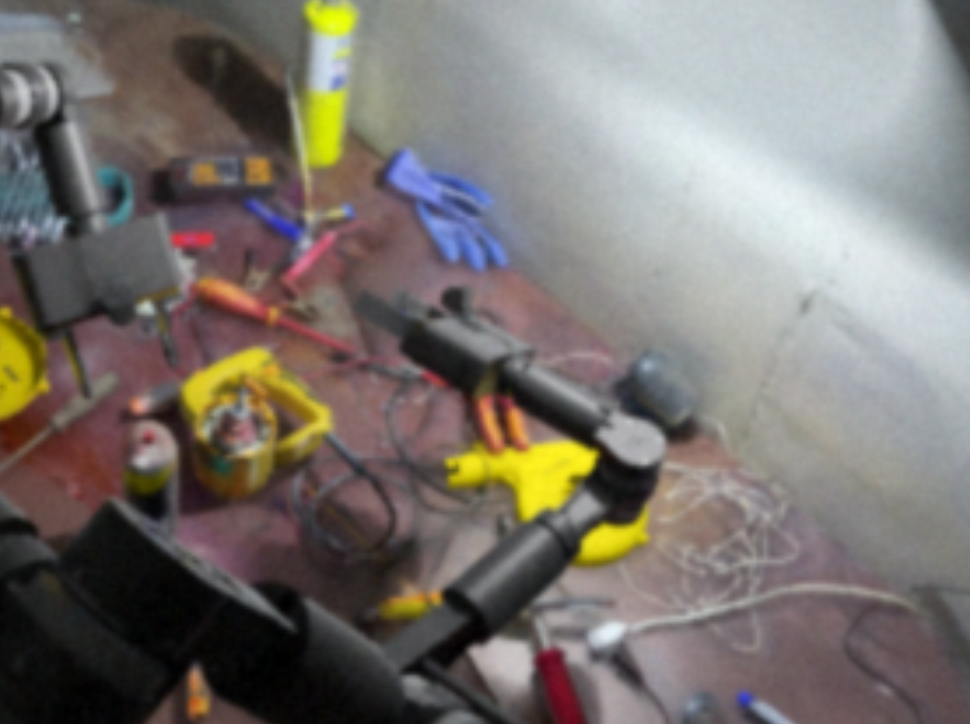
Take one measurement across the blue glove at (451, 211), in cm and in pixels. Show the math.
Physical size ≈ 21.4 cm
Edge pixels: (394, 154), (505, 265)
Size in the image = √((505 − 394)² + (265 − 154)²) = 157 px
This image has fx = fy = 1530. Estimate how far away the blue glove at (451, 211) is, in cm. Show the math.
Distance from the camera = focal length × physical size / size in the image = 1530 × 21.4 / 157 = 208.5 cm
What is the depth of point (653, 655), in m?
1.592
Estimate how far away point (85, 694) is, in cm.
84.2
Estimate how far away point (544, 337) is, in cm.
189.2
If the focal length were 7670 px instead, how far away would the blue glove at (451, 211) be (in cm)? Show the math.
Distance from the camera = focal length × physical size / size in the image = 7670 × 21.4 / 157 = 1045.5 cm
